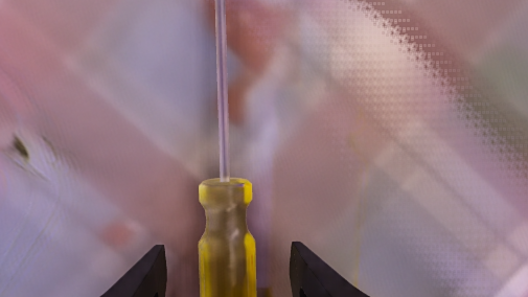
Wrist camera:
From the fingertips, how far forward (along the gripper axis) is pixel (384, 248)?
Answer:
0.5 inches.
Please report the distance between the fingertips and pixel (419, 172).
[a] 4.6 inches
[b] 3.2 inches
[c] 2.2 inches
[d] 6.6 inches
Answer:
b
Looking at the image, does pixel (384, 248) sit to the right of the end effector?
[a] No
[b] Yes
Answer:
b
